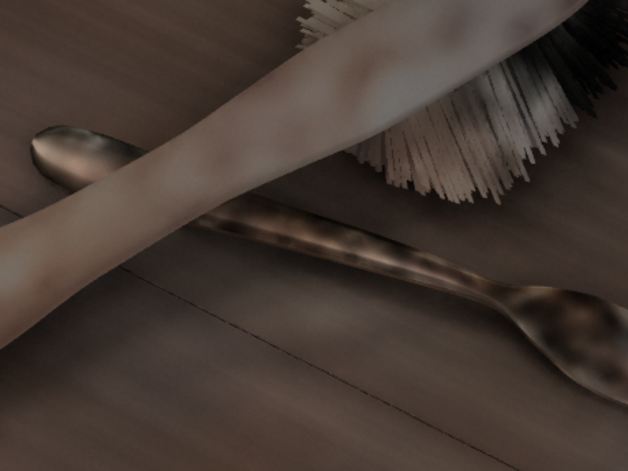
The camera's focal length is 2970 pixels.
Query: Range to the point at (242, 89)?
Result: about 28.6 inches
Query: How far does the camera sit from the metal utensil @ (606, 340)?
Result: about 27.5 inches
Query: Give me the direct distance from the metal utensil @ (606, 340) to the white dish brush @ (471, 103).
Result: about 2.5 inches
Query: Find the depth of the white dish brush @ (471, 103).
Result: about 27.7 inches
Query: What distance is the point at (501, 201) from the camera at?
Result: about 28.3 inches
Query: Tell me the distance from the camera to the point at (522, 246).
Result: about 28.1 inches
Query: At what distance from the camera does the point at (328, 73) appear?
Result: about 27.4 inches
